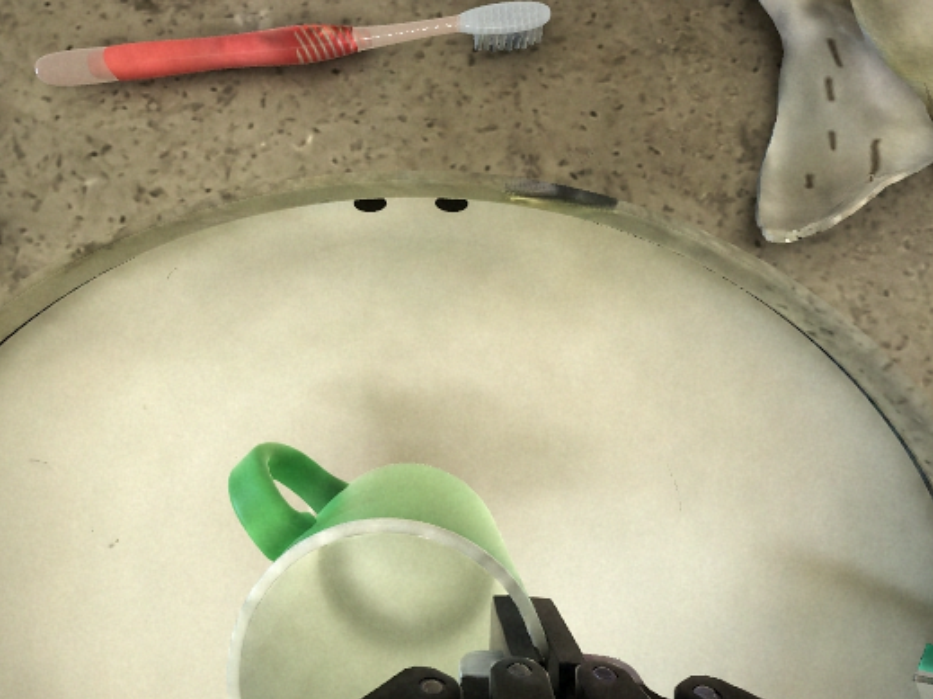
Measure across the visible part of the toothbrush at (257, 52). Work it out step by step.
Physical size ≈ 18.5 cm
Opposite edges: (39, 77), (548, 21)
Size in pixels = √((548 − 39)² + (77 − 21)²) = 512 px
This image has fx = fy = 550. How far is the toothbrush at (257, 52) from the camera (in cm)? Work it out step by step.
Distance = focal length × physical size ÷ size in pixels = 550 × 18.5 ÷ 512 = 19.9 cm
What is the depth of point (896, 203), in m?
0.207
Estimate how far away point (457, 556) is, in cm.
21.0
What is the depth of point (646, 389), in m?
0.290
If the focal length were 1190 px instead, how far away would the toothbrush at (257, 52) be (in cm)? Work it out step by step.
Distance = focal length × physical size ÷ size in pixels = 1190 × 18.5 ÷ 512 = 43.0 cm
